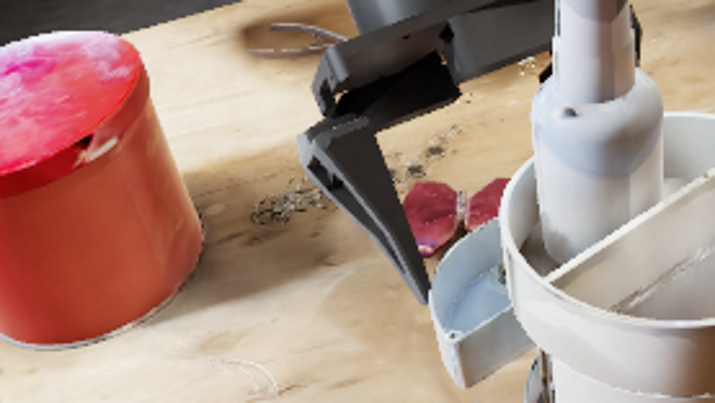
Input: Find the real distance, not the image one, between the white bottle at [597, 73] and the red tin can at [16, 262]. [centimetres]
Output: 31.9 centimetres
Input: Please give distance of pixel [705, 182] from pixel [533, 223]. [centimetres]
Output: 6.2 centimetres
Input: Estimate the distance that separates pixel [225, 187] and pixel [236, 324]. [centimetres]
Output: 12.1 centimetres
